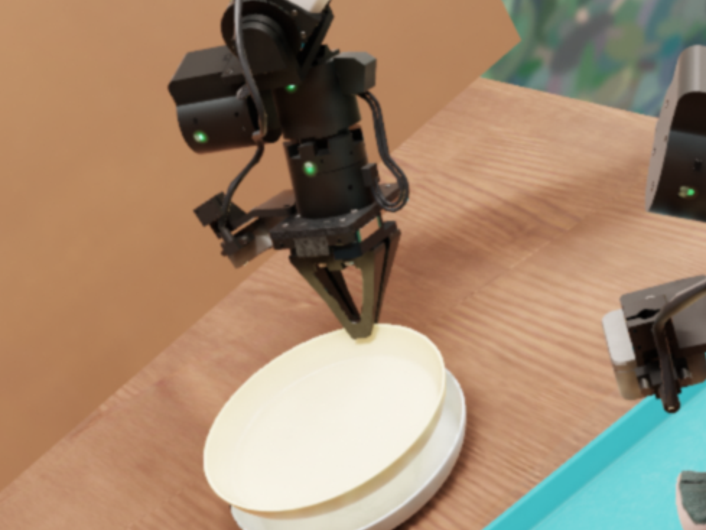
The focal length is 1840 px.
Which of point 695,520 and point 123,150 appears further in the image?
point 123,150

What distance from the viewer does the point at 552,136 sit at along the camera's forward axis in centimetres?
153.5

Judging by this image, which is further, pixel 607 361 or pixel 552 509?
pixel 607 361

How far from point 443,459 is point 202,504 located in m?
0.217

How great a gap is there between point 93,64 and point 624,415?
1.742 ft

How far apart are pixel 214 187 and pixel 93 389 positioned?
0.197 m

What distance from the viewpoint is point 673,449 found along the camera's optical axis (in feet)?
3.824

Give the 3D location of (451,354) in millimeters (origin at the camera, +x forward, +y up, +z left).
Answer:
(1361, -66, -72)

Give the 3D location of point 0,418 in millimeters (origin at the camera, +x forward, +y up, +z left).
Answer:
(1481, -124, 286)

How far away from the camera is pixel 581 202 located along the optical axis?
4.721 ft

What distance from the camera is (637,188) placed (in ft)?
4.656

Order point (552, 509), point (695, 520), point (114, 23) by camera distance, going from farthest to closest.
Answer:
1. point (114, 23)
2. point (552, 509)
3. point (695, 520)

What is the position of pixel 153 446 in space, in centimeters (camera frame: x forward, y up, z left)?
(144.5, -14.4, 15.7)

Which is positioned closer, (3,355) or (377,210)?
(377,210)

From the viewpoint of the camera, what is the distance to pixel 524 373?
130.4 centimetres

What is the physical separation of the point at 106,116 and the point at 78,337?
183 mm

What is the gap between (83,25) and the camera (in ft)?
4.738

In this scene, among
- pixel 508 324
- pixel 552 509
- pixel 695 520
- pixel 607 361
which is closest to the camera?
pixel 695 520

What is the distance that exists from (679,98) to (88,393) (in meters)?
0.852

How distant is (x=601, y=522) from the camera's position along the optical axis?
45.04 inches

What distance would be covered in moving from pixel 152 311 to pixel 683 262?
0.460 meters

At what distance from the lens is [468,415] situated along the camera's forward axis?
1.296 metres

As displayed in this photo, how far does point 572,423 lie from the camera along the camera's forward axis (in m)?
1.238
